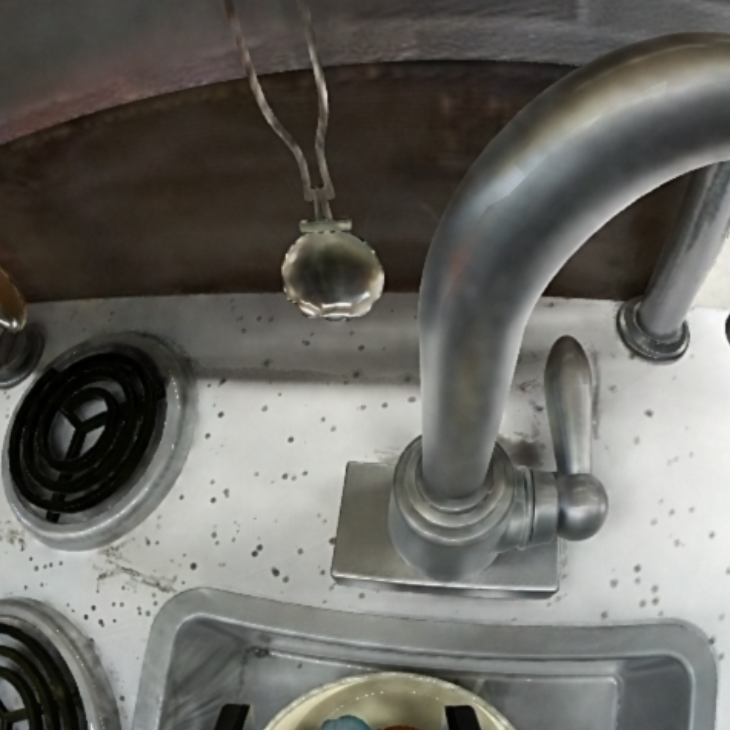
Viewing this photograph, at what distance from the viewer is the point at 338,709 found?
0.215 meters

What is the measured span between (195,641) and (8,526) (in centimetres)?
13.6

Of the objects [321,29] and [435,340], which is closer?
[435,340]

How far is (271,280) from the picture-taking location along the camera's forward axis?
0.295 meters

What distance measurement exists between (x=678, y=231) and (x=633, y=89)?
0.576 ft

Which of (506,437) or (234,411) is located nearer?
(506,437)

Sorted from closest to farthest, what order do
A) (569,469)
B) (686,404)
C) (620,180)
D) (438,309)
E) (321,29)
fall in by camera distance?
(620,180) → (438,309) → (321,29) → (569,469) → (686,404)

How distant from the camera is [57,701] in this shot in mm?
163

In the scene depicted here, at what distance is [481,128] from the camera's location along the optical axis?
7.61 inches

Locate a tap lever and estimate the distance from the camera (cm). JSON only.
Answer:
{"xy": [578, 515], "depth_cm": 15.1}

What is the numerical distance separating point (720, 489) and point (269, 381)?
23.4 cm

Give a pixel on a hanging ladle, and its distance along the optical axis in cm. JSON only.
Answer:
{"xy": [343, 275], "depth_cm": 19.2}

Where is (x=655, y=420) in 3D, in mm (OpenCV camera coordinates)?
(143, 26, 217)

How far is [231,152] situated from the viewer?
0.218 m

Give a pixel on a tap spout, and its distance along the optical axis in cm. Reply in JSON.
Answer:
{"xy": [675, 122], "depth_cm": 4.5}

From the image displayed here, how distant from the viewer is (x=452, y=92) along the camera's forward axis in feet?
0.594

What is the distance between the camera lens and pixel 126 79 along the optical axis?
0.154m

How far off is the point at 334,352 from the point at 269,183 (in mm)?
93

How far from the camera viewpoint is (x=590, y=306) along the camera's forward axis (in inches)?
10.19

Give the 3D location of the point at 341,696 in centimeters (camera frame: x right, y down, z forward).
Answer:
(-1.1, 16.9, 21.7)
